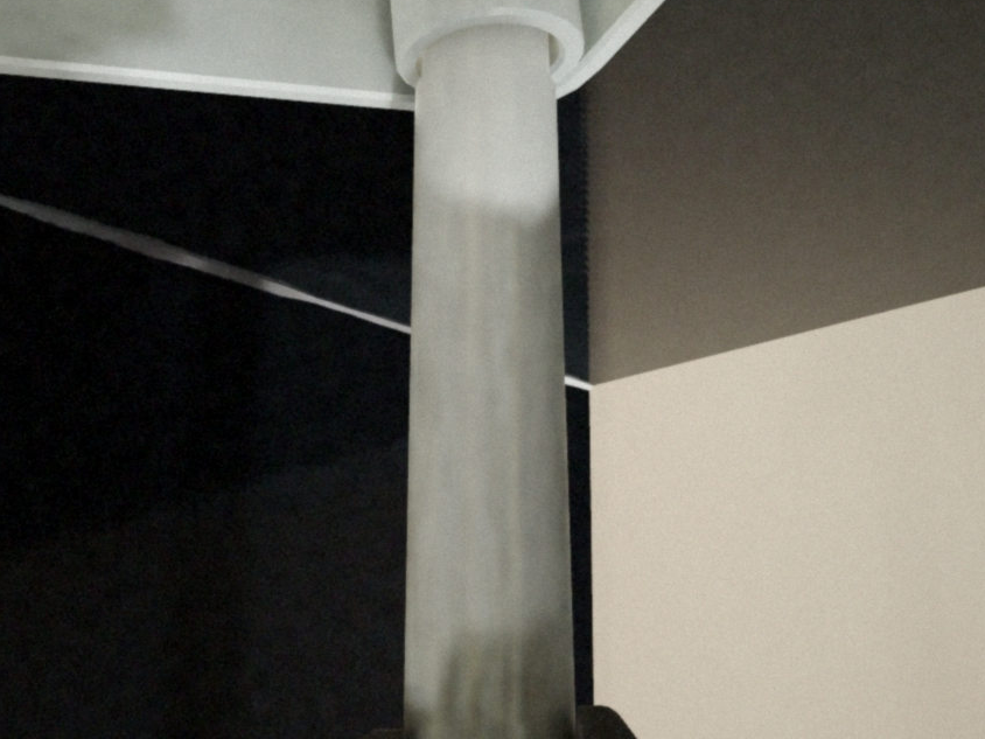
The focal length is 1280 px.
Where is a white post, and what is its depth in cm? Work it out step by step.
Position in the image: (500, 100)
Edges: (409, 381), (564, 381)
Span in the image = 564 - 409 = 155 px
True span ≈ 1.4 cm
Depth = focal length * true span / span in the image = 1280 * 1.4 / 155 = 11.6 cm
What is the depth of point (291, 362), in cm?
29.7
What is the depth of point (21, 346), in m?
0.25
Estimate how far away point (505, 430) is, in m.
0.11
